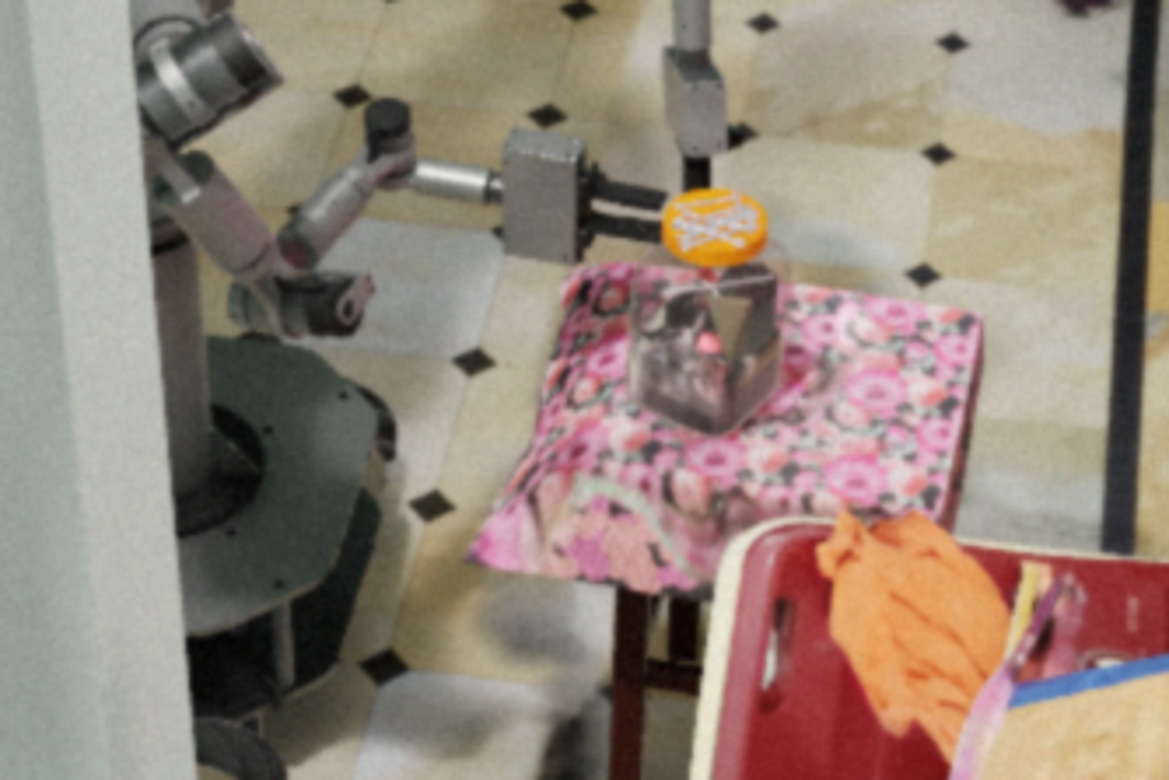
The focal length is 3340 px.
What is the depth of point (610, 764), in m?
3.904
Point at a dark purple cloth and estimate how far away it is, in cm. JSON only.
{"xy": [1086, 1], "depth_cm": 547.3}
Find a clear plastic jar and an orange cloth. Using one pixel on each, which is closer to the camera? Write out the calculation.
Clear plastic jar: at (715, 337), depth ~ 357.1 cm
Orange cloth: at (894, 624), depth ~ 300.8 cm
Compare the depths: 300.8 < 357.1
Closer to the camera: orange cloth
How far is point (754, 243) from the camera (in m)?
3.554
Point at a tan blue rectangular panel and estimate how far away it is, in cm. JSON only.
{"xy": [1093, 757], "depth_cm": 272.3}
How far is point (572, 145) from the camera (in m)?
3.577
